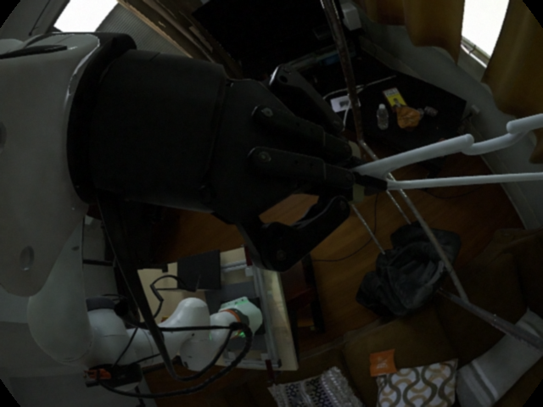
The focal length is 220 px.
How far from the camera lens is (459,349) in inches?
26.21

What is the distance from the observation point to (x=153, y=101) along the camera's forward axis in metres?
0.063

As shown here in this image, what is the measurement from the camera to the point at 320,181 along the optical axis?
11.6cm

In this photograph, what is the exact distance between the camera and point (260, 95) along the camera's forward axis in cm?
11.3

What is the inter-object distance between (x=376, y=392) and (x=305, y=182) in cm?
132.0

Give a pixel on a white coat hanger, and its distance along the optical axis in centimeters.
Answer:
(461, 144), 8.2 centimeters

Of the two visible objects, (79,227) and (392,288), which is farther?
(392,288)

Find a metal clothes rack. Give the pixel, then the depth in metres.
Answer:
(486, 315), 0.315 metres

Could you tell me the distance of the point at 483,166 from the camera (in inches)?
44.17

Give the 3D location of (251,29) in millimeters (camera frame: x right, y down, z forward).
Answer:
(-150, -1313, 1314)

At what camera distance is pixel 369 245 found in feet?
4.719

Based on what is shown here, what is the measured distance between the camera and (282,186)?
10.8 cm

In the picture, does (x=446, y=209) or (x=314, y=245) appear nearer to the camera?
(x=314, y=245)

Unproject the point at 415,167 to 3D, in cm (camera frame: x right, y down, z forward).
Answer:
(106.0, -26.6, 139.0)

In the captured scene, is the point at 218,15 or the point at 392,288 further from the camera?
the point at 218,15

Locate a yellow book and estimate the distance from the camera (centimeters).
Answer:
[393,102], 111.1 centimeters

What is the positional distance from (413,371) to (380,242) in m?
0.896

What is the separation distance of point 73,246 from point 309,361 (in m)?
1.317

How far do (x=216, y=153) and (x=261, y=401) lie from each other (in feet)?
5.302

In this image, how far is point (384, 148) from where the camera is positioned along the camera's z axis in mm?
1525
